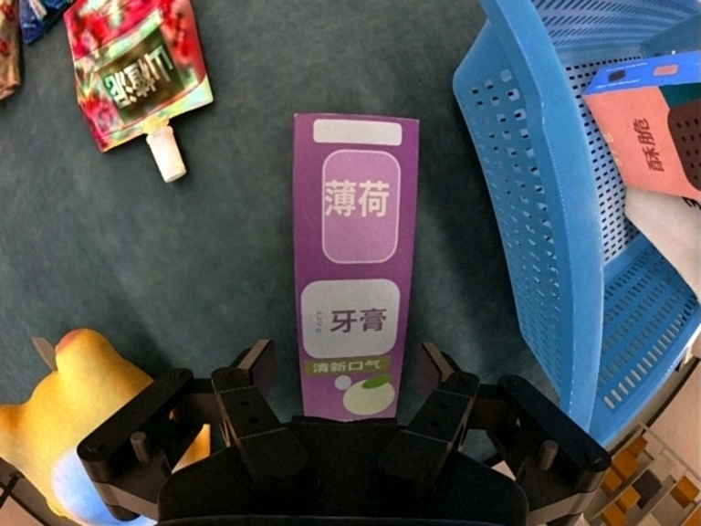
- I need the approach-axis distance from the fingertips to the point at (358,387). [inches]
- 0.3 inches
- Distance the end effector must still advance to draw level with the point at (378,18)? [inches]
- 0.3 inches
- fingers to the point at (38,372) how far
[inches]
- 11.7 inches
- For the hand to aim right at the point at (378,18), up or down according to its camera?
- Up
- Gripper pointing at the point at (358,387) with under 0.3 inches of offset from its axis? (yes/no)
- No
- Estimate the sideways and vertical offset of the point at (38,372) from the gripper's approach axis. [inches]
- Left: 11.5 inches, down: 2.2 inches
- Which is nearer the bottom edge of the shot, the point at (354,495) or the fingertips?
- The point at (354,495)
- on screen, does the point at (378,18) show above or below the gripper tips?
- Above
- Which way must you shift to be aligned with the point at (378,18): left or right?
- Right
